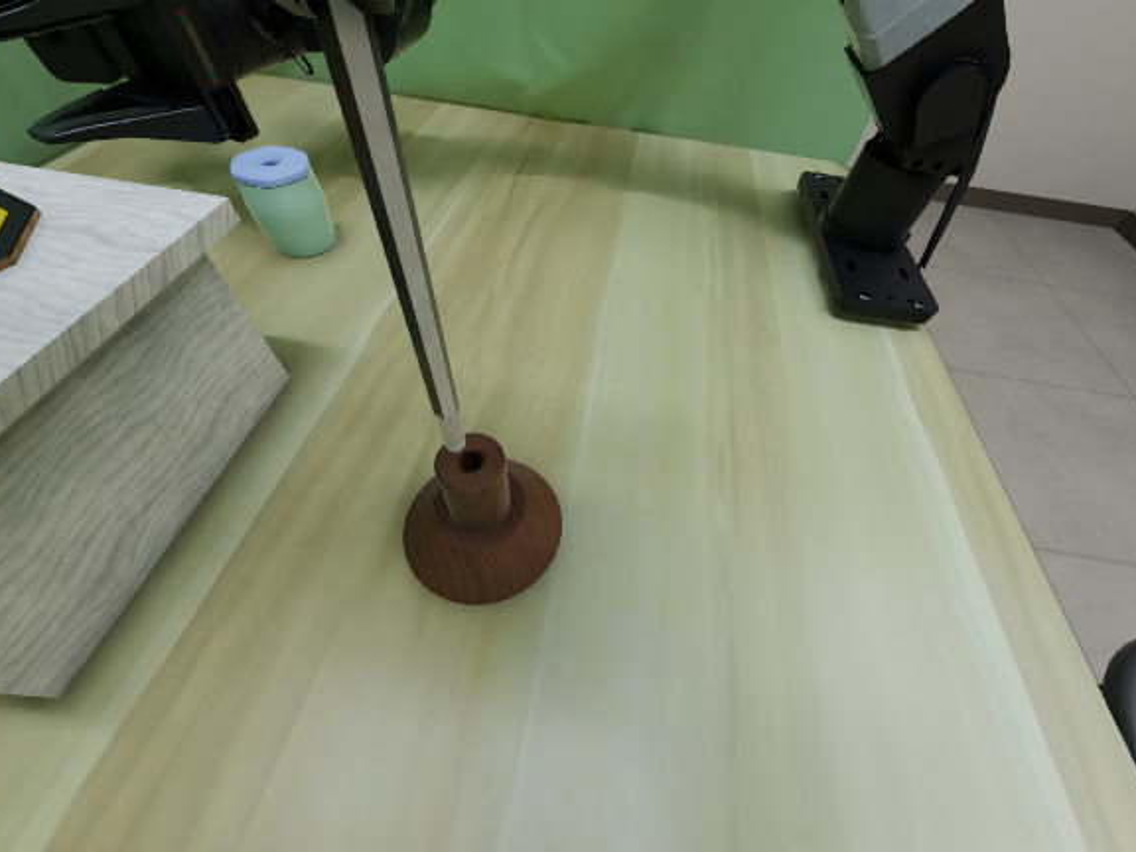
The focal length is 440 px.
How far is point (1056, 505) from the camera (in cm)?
113.4
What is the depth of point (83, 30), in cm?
27.0
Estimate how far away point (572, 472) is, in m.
0.232
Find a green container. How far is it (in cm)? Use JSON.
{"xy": [294, 225], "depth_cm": 29.6}
